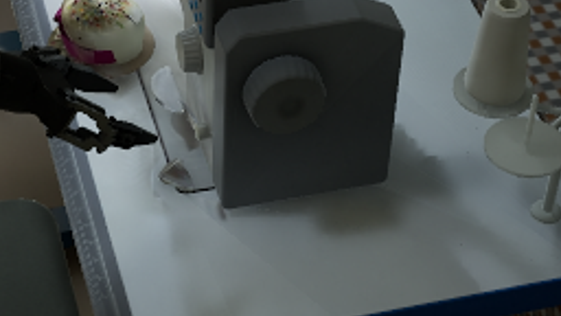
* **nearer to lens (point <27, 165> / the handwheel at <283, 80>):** handwheel at <283, 80>
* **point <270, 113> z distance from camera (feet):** 5
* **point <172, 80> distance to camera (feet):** 6
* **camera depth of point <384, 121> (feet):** 5
